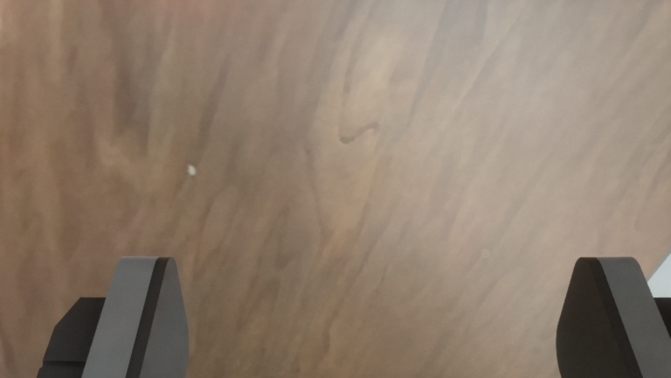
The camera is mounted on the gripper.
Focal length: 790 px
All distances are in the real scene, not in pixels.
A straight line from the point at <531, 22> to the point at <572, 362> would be 29.7 centimeters long.
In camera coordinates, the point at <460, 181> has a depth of 44.1 centimeters.
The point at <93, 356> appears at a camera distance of 9.2 centimeters.
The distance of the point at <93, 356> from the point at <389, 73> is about 32.4 centimeters.
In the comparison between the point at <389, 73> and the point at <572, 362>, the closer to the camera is the point at <572, 362>.
